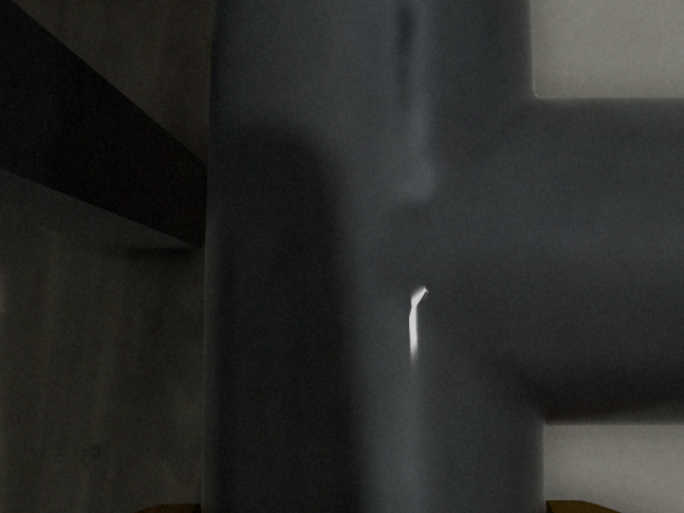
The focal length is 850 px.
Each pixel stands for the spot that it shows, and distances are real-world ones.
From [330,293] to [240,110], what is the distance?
0.064 ft

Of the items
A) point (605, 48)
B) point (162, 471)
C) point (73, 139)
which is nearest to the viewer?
point (605, 48)

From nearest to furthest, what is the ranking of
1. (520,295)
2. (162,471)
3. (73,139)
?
(520,295)
(73,139)
(162,471)

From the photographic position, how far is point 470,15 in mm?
75

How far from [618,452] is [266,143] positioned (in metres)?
0.060

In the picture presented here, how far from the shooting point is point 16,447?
1.347 feet

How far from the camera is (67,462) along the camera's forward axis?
0.408m

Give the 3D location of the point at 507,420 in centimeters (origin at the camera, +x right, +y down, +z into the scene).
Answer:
(1.4, 1.4, 7.2)

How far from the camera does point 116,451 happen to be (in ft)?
1.336

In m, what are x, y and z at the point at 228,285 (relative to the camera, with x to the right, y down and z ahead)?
(-0.010, 0.003, 0.076)

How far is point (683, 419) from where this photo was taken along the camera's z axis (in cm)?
7.8

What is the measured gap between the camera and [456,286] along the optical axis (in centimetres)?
7.0

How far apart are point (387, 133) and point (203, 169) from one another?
349mm

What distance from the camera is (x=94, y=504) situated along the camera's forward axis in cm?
40.6

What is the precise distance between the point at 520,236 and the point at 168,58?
0.381 meters

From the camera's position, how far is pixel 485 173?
0.072 metres

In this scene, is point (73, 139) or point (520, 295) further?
point (73, 139)

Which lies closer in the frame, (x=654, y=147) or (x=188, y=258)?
(x=654, y=147)

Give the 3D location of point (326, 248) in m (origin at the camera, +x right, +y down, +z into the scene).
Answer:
(-0.001, -0.001, 0.070)

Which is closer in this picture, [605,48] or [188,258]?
[605,48]

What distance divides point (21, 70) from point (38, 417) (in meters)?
0.241

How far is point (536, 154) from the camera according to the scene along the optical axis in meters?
0.072
